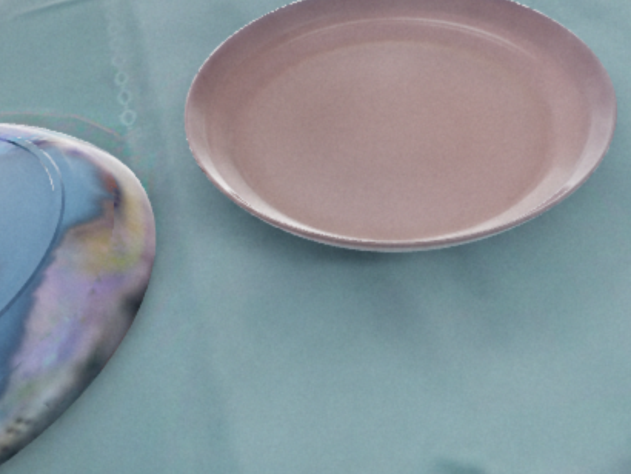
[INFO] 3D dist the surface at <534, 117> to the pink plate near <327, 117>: 13.1 cm.
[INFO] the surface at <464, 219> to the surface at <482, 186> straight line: 2.8 cm.
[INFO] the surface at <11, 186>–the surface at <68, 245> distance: 6.2 cm.
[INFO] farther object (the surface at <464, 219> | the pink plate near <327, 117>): The pink plate near <327, 117>.
